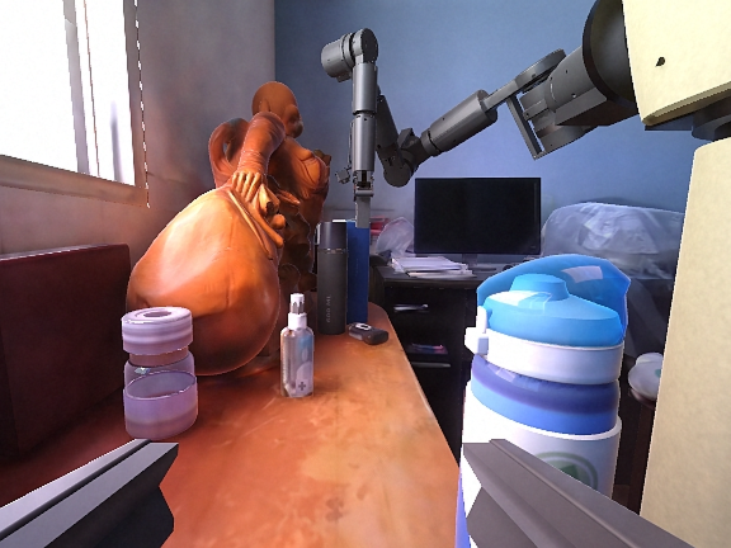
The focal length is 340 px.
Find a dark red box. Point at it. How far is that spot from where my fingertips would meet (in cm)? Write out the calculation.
Where the fingertips would meet: at (321, 465), depth: about 10.3 cm
Dark red box: at (29, 372), depth: about 34.1 cm
Forward = object depth - fingertip depth = 34.1 - 10.3 = 23.8 cm
Right of the fingertips: about -29.6 cm
Down from the fingertips: about 4.0 cm
Total distance = sqrt(forward^2 + right^2 + down^2) = sqrt(23.8^2 + (-29.6)^2 + 4.0^2) = 38.2 cm
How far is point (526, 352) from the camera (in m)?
0.159
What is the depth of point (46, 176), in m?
0.403
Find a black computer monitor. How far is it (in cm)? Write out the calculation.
Pixel: (457, 204)
Opposite edges: (413, 224), (540, 224)
Size in the image = 540 - 413 = 127 px
Actual size: about 48.6 cm
Depth = focal length * actual size / size in the image = 340 * 48.6 / 127 = 130.1 cm
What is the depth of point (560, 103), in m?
0.545
